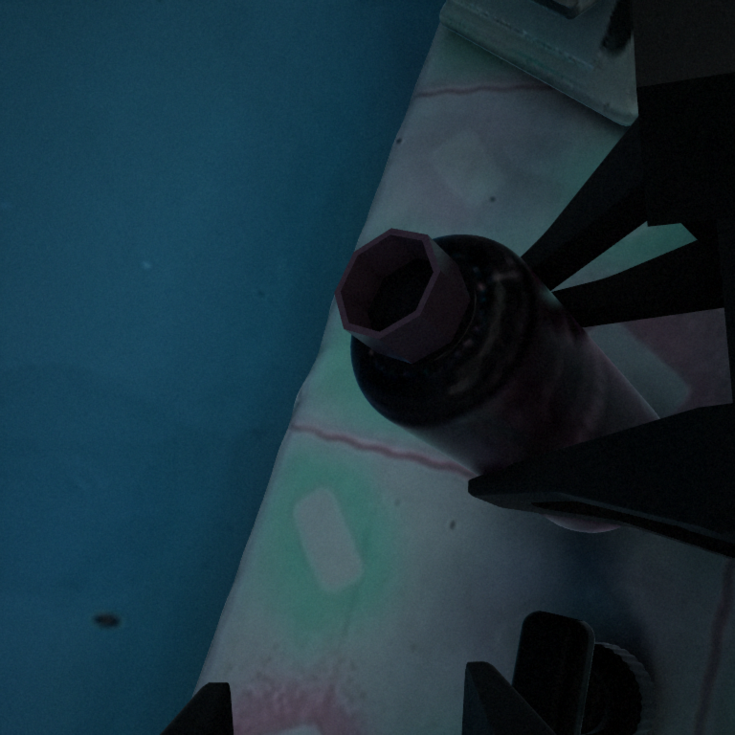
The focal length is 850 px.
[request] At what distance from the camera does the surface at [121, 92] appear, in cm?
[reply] Roughly 29.7 centimeters.
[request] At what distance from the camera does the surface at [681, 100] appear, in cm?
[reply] Roughly 8.0 centimeters.
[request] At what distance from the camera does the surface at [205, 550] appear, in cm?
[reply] Roughly 35.5 centimeters.
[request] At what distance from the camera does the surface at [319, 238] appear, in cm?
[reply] Roughly 38.9 centimeters.
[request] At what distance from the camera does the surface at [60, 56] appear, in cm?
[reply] Roughly 27.7 centimeters.
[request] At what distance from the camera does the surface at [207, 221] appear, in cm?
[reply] Roughly 33.5 centimeters.
